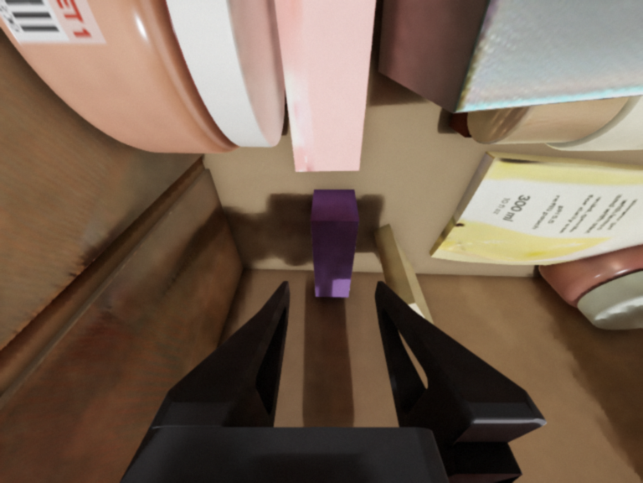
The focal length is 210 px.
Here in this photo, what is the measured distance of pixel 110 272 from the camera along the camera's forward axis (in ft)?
0.337

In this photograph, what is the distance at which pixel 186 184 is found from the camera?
157mm

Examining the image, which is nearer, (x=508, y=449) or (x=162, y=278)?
(x=508, y=449)

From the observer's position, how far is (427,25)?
0.204 feet

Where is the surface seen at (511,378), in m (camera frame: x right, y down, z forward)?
(0.176, 0.127, 0.190)

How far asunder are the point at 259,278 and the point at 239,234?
66mm

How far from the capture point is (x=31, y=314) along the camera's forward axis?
0.238 ft

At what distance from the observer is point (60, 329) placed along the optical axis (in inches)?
3.30

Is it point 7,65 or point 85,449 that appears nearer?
point 7,65

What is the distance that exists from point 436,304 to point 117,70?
297mm

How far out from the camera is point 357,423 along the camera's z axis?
0.168 m

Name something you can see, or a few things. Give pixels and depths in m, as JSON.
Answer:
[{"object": "light pink box", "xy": [316, 31], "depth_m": 0.098}, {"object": "lidded jar", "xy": [612, 266], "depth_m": 0.188}, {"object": "purple box", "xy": [332, 257], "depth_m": 0.187}]

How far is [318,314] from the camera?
0.765 ft

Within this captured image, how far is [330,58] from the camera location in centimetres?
10.5

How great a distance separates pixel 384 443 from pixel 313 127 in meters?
0.143

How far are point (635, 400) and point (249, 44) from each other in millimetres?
378

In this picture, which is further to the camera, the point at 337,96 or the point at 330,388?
the point at 330,388

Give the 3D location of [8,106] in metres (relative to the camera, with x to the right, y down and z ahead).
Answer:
(-0.100, -0.043, 0.066)
